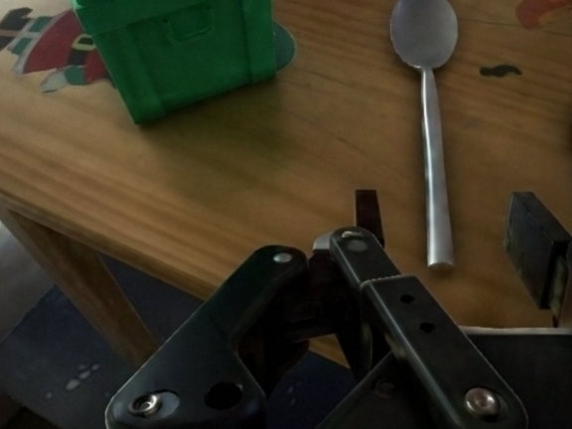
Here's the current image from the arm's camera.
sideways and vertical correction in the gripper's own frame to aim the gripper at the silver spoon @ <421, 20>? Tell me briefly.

The gripper should go 7mm to the right and 54mm up.

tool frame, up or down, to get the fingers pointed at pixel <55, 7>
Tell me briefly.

It's up in the gripper's frame.

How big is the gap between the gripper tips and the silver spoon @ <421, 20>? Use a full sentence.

The straight-line distance between the gripper tips and the silver spoon @ <421, 20> is 139mm.

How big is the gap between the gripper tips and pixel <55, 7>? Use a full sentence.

The straight-line distance between the gripper tips and pixel <55, 7> is 257mm.

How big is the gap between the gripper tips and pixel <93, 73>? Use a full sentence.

The straight-line distance between the gripper tips and pixel <93, 73> is 190mm.

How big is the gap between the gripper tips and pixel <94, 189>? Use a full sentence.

The straight-line distance between the gripper tips and pixel <94, 189> is 140mm.

